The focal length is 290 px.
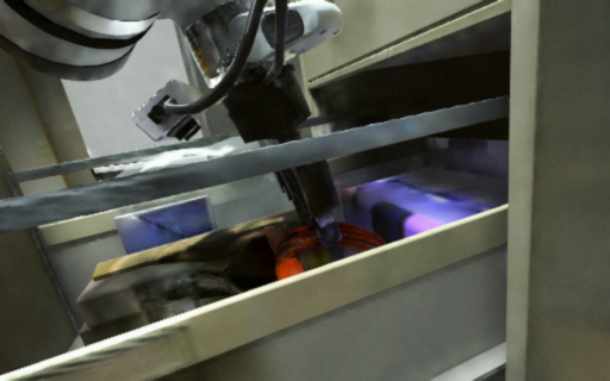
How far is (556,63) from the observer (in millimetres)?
159

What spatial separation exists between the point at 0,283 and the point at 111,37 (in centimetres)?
31.0

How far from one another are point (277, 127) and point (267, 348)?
0.549 feet

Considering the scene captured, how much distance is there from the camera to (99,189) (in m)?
0.132

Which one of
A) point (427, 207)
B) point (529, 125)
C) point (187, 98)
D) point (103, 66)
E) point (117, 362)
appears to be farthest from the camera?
point (427, 207)

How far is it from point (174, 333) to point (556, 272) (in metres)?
0.244

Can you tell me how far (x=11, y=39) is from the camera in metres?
0.212

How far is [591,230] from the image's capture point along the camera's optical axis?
0.655 feet

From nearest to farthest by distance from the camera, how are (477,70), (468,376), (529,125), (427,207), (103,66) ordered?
(529,125) < (468,376) < (103,66) < (427,207) < (477,70)

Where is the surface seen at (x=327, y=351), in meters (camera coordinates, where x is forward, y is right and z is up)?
(0.182, 0.014, -0.102)

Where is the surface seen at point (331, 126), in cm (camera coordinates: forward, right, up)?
(51.4, 4.8, 11.3)

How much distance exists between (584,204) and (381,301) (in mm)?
149

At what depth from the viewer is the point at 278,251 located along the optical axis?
12.53 inches

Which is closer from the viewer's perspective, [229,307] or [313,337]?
[229,307]

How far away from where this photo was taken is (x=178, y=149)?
423mm

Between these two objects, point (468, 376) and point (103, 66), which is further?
point (103, 66)

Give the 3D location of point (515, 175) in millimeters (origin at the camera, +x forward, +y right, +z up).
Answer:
(180, 131, 9)

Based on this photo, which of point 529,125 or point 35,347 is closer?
point 529,125

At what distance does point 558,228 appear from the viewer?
0.188 meters

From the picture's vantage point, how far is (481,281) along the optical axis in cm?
21.5

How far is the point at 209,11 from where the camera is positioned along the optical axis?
217 mm

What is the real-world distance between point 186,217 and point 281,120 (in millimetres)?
249

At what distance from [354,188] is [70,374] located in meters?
0.393
